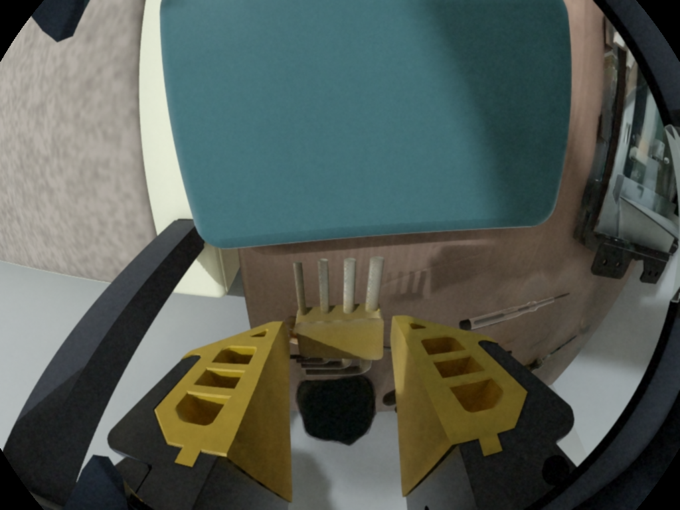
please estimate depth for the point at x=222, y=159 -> It's 10.4 cm away.
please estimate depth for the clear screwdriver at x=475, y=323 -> It's 19.9 cm away.
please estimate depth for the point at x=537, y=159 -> It's 10.4 cm away.
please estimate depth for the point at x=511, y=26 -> It's 7.1 cm away.
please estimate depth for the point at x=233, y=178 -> It's 10.9 cm away.
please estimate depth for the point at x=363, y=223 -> It's 12.2 cm away.
